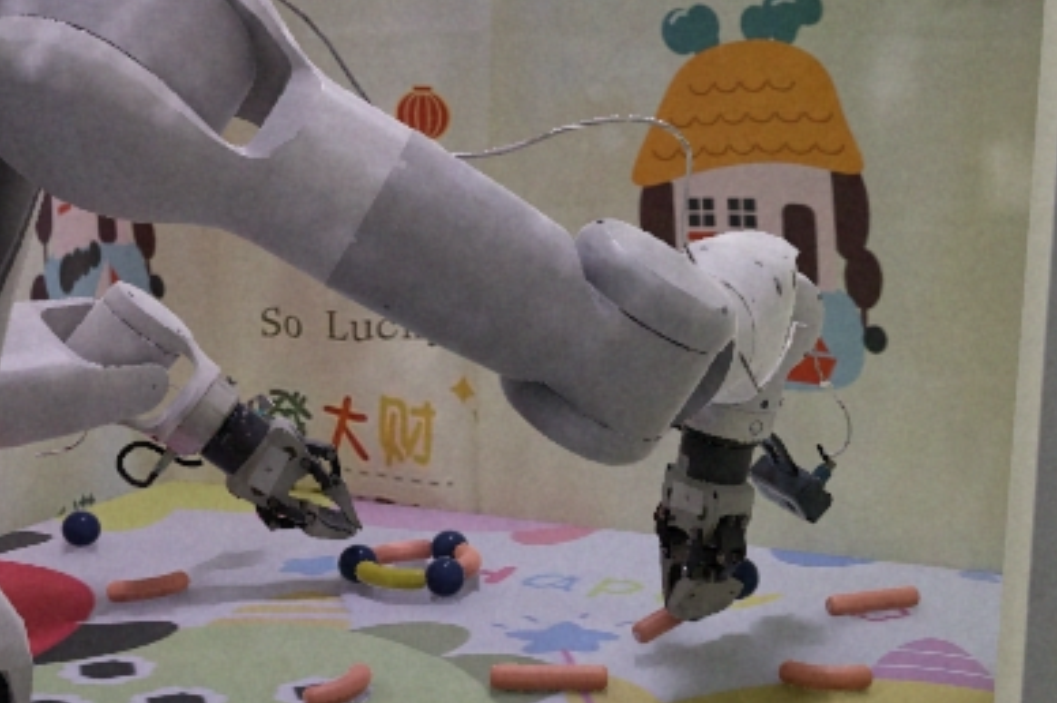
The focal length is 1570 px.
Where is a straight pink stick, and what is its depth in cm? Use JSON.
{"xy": [543, 674], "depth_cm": 114.7}
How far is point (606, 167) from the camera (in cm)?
155.1
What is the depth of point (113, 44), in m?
0.714
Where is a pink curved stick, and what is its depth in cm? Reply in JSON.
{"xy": [840, 682], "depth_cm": 115.7}
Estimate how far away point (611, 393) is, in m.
0.828
